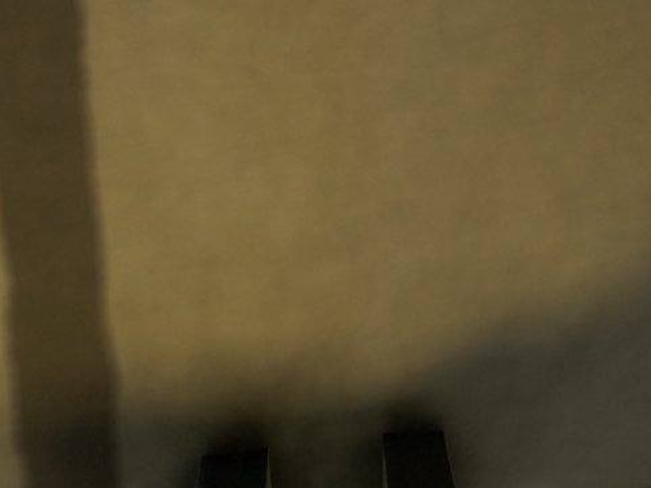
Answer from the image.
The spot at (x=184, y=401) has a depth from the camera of 151 millimeters.
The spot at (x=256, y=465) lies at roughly 150 millimeters from the camera.
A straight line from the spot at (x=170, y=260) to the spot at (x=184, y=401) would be 15 millimeters long.
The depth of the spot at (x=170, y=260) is 146 millimeters.
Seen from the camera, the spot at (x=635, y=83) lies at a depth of 153 millimeters.
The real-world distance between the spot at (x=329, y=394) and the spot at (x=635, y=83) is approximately 46 millimeters.
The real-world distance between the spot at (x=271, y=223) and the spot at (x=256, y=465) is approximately 25 millimeters.
